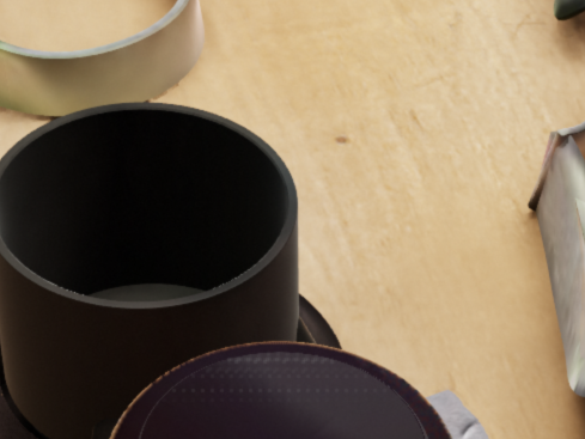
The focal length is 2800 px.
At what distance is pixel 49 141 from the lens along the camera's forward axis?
72.5 cm

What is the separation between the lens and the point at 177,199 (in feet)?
2.46

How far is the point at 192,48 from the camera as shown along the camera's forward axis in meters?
0.84

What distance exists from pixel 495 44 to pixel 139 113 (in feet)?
0.55

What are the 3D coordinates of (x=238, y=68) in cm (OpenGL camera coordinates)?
(-1.6, 4.6, -84.9)

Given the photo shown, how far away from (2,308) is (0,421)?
1.49 inches

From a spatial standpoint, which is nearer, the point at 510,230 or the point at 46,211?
the point at 46,211

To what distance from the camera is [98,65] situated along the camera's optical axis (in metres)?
0.82

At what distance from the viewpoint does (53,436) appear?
0.71 metres

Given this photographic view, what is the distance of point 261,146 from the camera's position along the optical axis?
718mm

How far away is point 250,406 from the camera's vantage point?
0.56 meters

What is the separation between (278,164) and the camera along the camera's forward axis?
0.71 metres

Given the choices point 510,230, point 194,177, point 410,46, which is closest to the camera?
point 194,177

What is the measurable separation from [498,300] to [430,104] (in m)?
0.09

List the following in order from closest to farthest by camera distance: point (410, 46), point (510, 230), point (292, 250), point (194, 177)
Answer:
point (292, 250), point (194, 177), point (510, 230), point (410, 46)

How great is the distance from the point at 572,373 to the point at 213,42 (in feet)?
0.65

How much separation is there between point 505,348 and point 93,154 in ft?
0.41

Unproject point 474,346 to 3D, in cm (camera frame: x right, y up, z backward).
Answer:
(4.9, -3.4, -75.9)

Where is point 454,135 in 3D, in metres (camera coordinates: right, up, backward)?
(0.048, 0.025, -0.826)

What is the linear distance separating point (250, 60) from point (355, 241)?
88mm

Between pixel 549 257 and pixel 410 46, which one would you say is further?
pixel 410 46

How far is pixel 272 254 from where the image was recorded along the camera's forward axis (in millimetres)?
687

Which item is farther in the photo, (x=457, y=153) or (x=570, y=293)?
(x=457, y=153)
